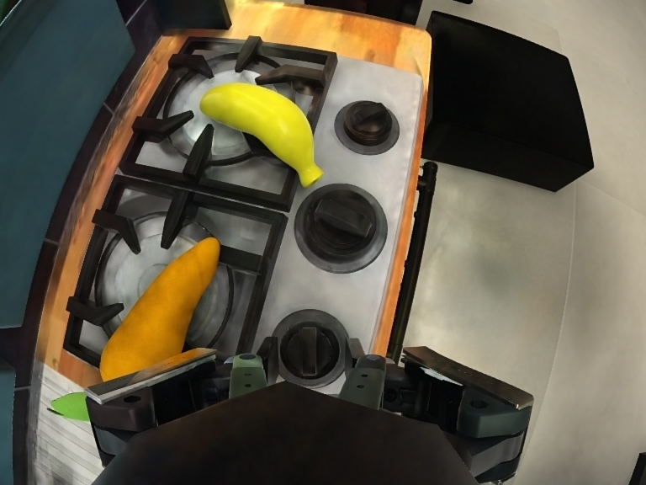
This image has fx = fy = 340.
From the look of it, the spot at 225,274 is 8 in from the camera.
Relative to the camera, the yellow banana at 259,109 sits at a depth of 7 in.
The depth of the black box at 536,138 is 27 in.
